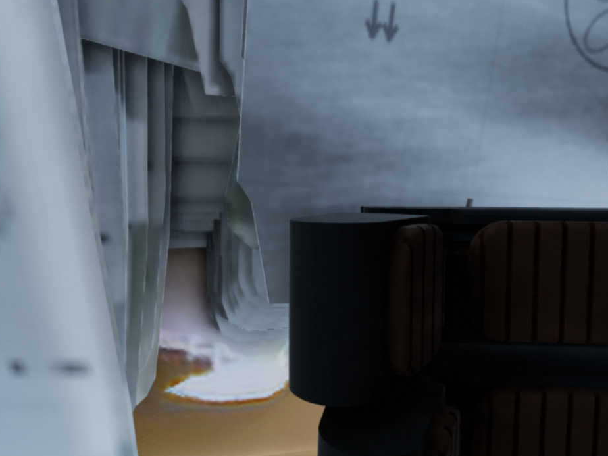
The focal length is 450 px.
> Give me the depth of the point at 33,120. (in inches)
Maybe 3.1 inches.
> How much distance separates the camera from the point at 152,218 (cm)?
Close to 15.4 centimeters.
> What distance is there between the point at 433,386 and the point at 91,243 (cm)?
Approximately 6.3 centimeters.
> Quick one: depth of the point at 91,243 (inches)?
It's roughly 3.2 inches from the lens.
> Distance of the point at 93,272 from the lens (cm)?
The point at 93,272 sits about 8.3 centimeters away.
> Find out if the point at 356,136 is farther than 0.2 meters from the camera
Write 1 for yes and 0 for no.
0
